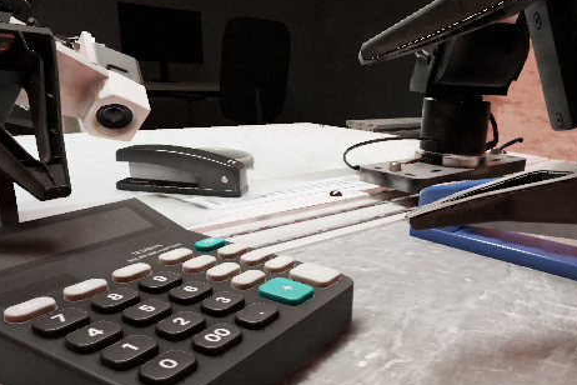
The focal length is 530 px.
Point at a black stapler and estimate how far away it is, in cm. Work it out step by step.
Pixel: (207, 173)
Edge pixels: (128, 166), (247, 174)
Span in pixels = sqrt((247 - 128)^2 + (174 - 166)^2) = 119 px
Physical span: about 9.7 cm
Distance from the camera = focal length * physical span / span in pixels = 530 * 9.7 / 119 = 43.2 cm
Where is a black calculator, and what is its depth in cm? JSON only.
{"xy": [99, 354], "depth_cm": 16.0}
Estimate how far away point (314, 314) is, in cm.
20.1
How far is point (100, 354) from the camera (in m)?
0.15
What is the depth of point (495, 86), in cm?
48.4
